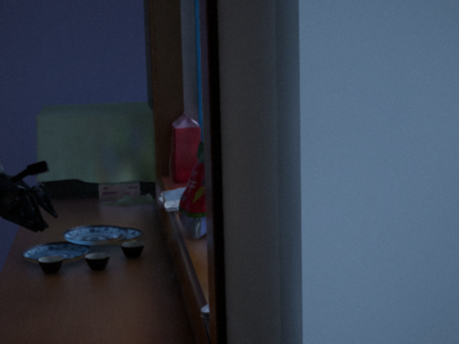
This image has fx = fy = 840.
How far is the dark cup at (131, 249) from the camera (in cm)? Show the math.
True span: about 5.3 cm
Edges: (122, 251), (143, 248)
Apparent span = sqrt((143 - 122)^2 + (251 - 248)^2) = 21 px
Depth = focal length * true span / apparent span = 840 * 5.3 / 21 = 212.0 cm
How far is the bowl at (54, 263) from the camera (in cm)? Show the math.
True span: about 5.2 cm
Edges: (39, 265), (61, 265)
Apparent span = 61 - 39 = 22 px
Depth = focal length * true span / apparent span = 840 * 5.2 / 22 = 198.5 cm
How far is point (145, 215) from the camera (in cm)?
266.3
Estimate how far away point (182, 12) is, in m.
2.701
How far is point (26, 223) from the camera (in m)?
1.772
